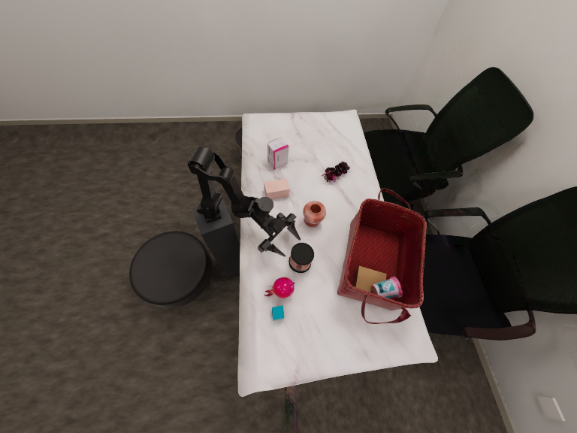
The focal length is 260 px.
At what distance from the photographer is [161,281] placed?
4.838 feet

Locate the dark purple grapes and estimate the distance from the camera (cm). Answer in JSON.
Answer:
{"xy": [336, 172], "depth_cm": 124.9}

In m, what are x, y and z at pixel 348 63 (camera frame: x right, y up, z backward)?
(0.468, 1.182, -2.006)

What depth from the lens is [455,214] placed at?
127.6 cm

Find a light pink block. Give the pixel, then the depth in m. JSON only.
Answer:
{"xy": [273, 192], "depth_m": 1.135}

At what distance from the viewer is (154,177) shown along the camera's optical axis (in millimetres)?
2048

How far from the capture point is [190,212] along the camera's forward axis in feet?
6.319

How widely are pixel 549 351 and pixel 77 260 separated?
2.668 meters

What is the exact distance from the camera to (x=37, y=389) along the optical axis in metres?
1.387

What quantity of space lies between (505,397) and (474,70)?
185.7cm

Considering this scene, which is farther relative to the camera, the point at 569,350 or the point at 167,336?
the point at 167,336

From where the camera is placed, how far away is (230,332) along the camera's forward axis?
1568mm

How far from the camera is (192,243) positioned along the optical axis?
1589 mm

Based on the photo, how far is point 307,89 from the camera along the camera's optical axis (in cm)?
217.1

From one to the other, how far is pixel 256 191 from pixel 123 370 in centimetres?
127.2

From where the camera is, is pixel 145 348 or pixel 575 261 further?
pixel 145 348

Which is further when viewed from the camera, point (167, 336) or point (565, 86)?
point (167, 336)

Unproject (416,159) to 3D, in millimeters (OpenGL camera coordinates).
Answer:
(850, 377, -1722)

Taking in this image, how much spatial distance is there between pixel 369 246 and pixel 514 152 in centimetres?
93.6

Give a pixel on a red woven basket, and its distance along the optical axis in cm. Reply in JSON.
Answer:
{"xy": [385, 231], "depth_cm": 112.9}
